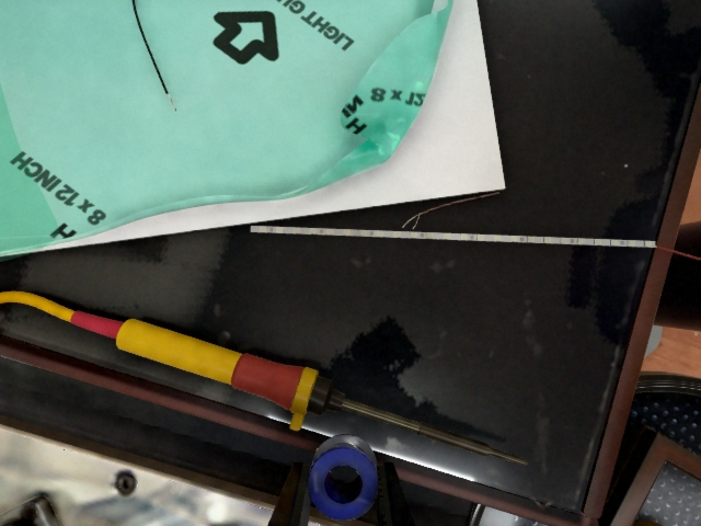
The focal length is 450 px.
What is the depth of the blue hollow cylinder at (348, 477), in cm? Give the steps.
Actual span: about 2.9 cm
Opposite edges: (308, 477), (377, 477)
Span in the image = 377 - 308 = 69 px
Distance = focal length * actual span / span in the image = 450 * 2.9 / 69 = 18.9 cm
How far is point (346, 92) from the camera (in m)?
0.23
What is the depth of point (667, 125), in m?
0.23
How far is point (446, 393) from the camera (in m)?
0.22
